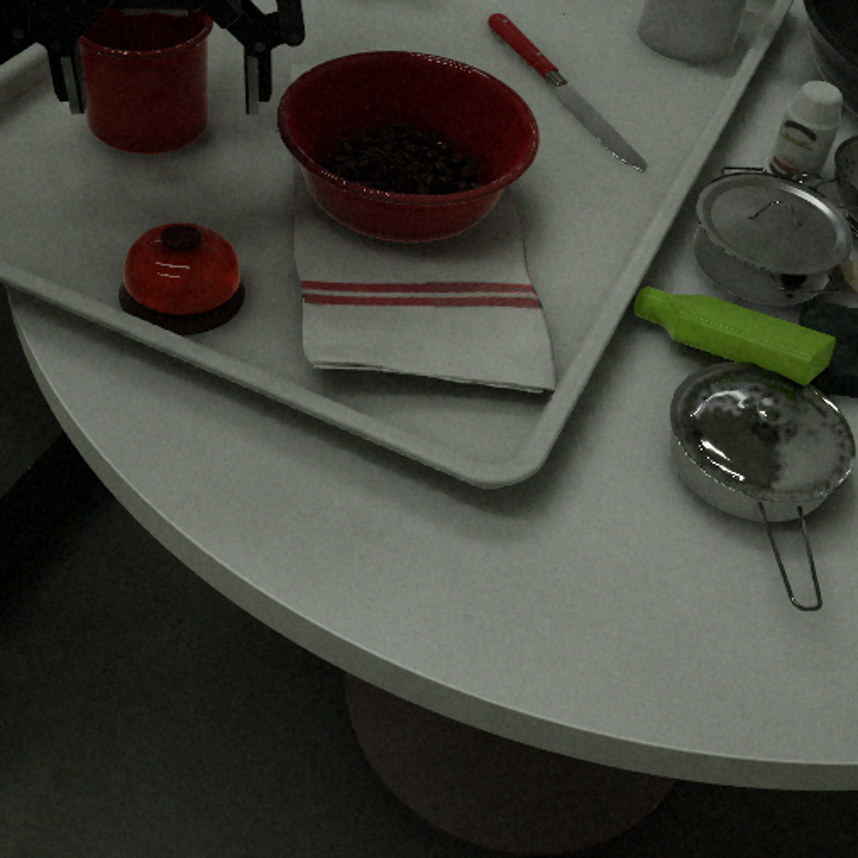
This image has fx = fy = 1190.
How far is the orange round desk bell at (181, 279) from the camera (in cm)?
65.0
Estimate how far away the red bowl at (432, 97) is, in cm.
72.7
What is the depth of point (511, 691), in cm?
54.0
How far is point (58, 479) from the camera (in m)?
1.412
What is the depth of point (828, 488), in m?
0.611
